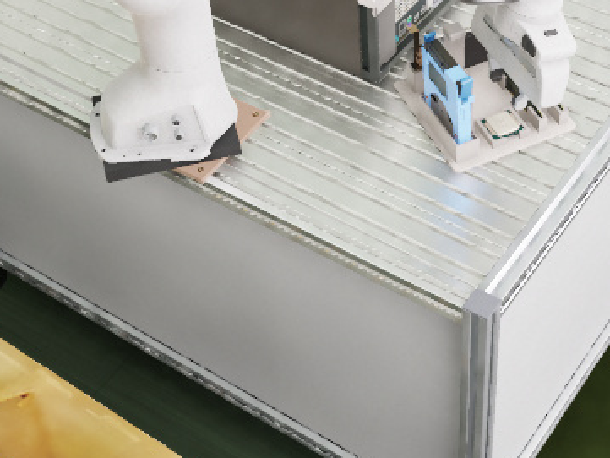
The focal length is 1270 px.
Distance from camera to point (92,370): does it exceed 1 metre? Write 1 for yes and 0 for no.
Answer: 1
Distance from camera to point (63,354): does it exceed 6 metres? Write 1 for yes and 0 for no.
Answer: 0
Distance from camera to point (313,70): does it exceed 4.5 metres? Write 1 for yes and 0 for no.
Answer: 0
